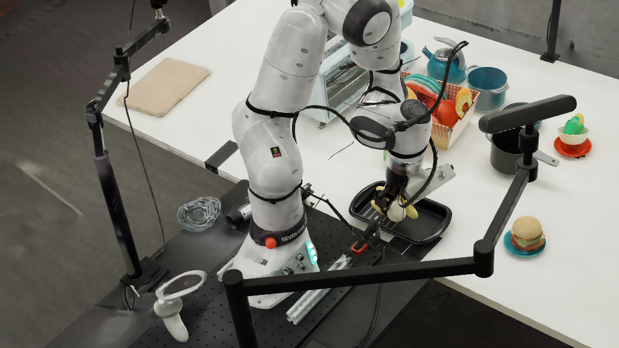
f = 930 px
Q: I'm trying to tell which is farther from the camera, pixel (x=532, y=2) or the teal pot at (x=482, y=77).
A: pixel (x=532, y=2)
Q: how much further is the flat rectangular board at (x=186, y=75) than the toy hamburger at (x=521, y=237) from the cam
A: 0.73 metres
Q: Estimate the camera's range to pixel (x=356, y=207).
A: 2.34 metres
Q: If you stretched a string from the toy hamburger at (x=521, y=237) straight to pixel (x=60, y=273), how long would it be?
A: 1.88 metres
